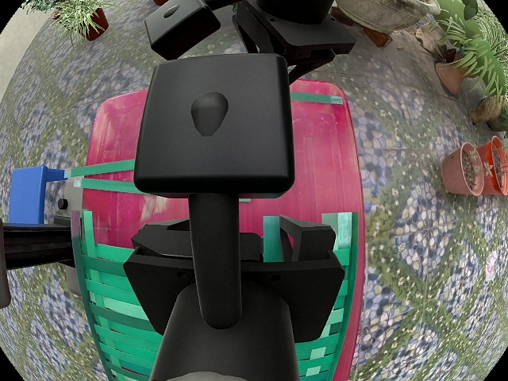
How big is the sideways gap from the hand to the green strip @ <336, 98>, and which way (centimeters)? 13.5 centimetres right
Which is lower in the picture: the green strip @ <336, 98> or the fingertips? The fingertips
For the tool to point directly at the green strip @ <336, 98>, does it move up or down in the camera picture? Up
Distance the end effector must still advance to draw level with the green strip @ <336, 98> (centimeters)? 13.9 centimetres
